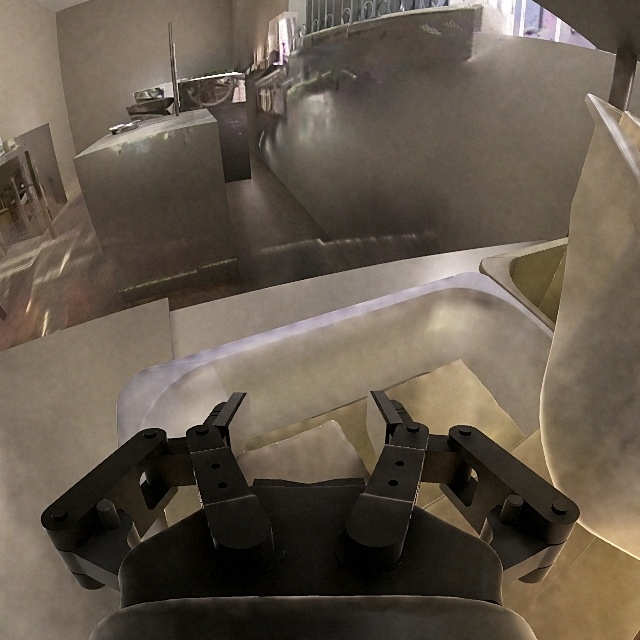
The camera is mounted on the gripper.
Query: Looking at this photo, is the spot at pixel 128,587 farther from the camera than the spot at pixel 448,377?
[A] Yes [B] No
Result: [B] No
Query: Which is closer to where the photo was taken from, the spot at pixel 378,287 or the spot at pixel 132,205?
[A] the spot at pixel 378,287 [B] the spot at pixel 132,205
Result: [A] the spot at pixel 378,287
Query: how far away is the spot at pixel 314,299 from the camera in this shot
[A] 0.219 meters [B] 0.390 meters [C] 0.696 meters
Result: [B] 0.390 meters
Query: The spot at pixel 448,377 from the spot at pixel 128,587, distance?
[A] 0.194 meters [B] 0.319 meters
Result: [A] 0.194 meters
